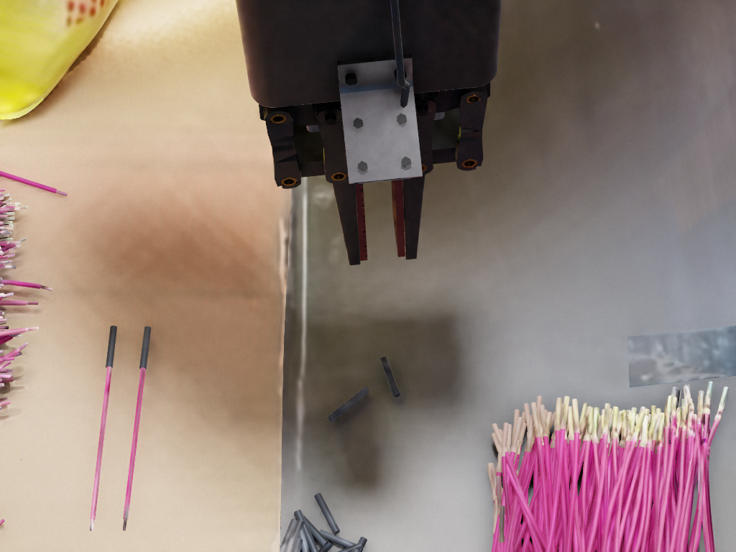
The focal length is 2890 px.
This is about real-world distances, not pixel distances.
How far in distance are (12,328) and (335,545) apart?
0.176m

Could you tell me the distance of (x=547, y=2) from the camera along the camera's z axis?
136.3 cm

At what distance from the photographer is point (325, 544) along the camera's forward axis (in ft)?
4.029

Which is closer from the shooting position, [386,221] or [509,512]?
[509,512]

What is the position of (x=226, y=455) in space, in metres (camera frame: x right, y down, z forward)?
(-0.061, 0.077, 1.247)

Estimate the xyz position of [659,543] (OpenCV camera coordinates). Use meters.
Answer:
(0.122, 0.112, 1.213)

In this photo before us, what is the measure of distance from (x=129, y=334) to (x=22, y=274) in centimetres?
5.7

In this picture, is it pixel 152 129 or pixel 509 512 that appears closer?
pixel 509 512

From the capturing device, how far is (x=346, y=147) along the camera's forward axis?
1.057 metres

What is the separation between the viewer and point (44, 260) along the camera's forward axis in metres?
1.293

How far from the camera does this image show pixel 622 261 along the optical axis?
129.6 cm

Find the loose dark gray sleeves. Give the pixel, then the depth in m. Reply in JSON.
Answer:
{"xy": [304, 537], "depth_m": 1.227}

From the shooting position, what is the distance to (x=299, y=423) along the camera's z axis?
1259 millimetres

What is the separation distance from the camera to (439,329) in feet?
4.201

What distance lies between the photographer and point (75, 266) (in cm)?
129.2

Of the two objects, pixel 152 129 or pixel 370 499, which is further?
pixel 152 129

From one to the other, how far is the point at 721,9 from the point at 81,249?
12.70 inches

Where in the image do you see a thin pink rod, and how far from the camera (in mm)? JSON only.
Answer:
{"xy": [605, 435], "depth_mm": 1231}

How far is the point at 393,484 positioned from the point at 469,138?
197 mm
